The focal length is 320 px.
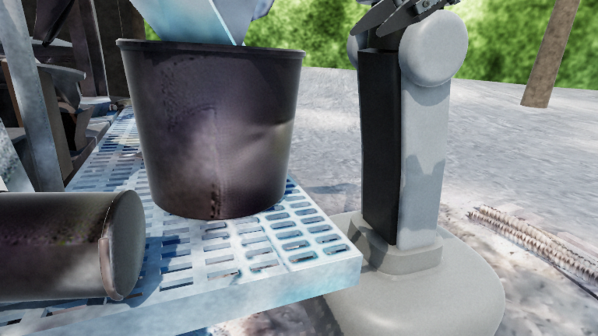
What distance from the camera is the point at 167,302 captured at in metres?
0.23

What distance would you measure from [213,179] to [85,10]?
730 millimetres

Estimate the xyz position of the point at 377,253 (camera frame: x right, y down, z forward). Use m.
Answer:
(0.211, 0.230, 0.856)

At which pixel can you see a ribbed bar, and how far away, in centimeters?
[495,215], 153.6 centimeters

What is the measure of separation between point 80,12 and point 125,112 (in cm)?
24.8

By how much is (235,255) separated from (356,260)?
11.3cm

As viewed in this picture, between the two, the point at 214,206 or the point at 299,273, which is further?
the point at 214,206

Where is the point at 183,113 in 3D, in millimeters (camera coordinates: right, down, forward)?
(-107, -51, 293)

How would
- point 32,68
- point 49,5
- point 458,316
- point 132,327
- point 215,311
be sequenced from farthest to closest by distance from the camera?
point 458,316
point 49,5
point 32,68
point 215,311
point 132,327

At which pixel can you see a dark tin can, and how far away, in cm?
[57,229], 19.6 cm

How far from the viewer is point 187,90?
11.18 inches

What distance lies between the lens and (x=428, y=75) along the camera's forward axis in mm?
621

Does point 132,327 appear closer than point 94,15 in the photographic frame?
Yes

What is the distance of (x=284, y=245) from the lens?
31.3 cm

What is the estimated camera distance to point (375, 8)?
37.3cm

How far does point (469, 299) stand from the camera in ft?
2.64

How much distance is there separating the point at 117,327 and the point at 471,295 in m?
0.85

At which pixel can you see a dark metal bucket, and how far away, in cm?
(240,103), 29.8 cm

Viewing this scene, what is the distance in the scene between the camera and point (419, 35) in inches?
23.08

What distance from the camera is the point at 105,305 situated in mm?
227
